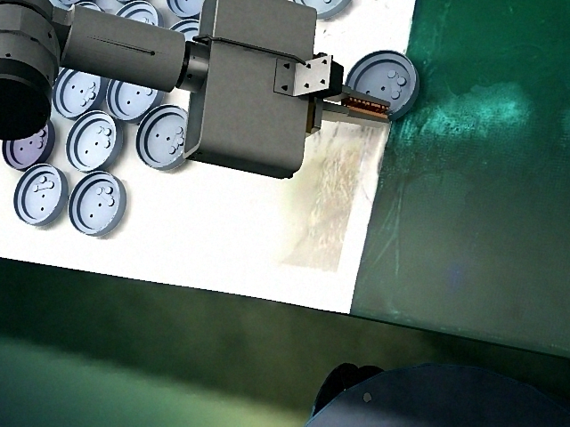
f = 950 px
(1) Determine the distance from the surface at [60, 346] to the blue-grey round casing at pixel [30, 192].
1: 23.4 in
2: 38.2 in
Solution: 2
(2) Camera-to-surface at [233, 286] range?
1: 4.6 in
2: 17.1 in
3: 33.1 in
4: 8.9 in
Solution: 3
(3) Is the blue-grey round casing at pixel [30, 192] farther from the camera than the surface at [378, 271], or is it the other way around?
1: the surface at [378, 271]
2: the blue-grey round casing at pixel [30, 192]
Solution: 2
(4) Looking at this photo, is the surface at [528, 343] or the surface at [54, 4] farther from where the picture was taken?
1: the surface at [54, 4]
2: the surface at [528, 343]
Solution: 1
